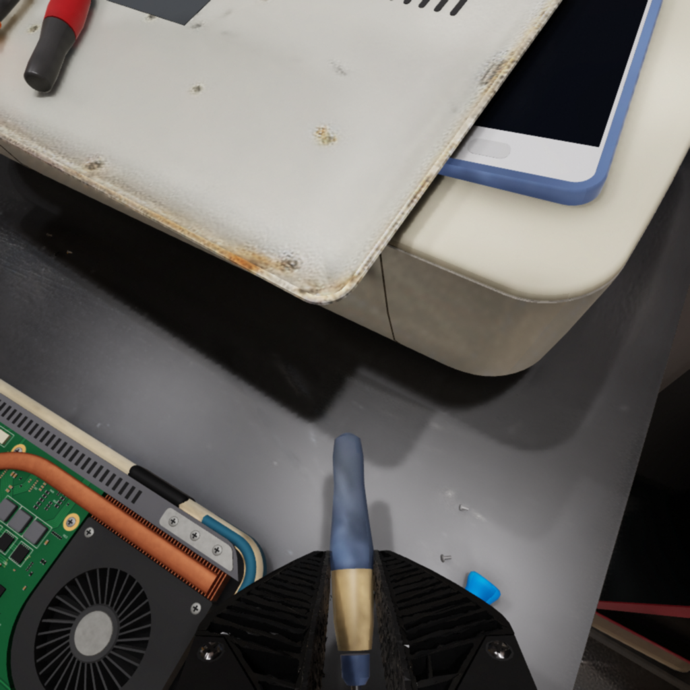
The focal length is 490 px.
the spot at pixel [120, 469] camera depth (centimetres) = 23.0
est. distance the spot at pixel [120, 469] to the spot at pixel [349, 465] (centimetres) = 12.5
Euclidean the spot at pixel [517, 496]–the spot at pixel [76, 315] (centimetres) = 26.8
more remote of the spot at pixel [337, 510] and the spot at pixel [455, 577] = spot at pixel [455, 577]
